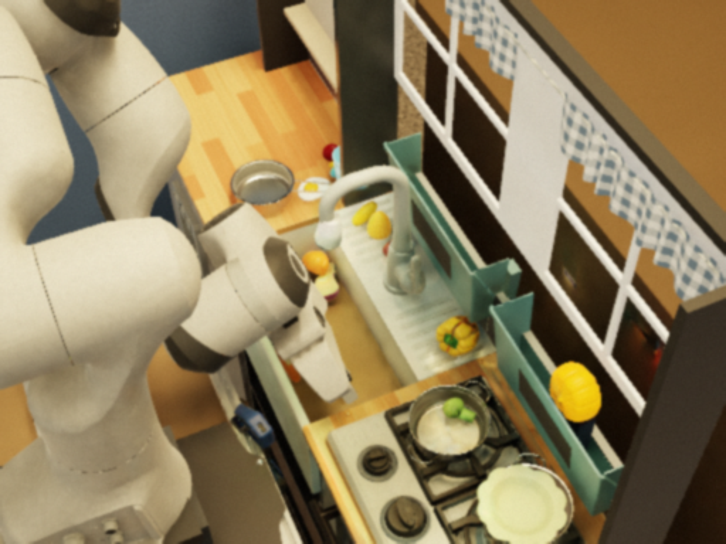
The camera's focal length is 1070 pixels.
Question: The orange fruit at 316,267 and the knob at 377,465: which is further from the camera?
Answer: My answer is the orange fruit.

Question: Next, the distance between the orange fruit at 316,267 and the pale yellow scalloped plate at 514,510. A rough figure will do.
Answer: About 0.5 m, straight-line.

Question: From where the camera sits, does the pale yellow scalloped plate at 514,510 lie nearer than the spot at 380,238? True or false?
Answer: true

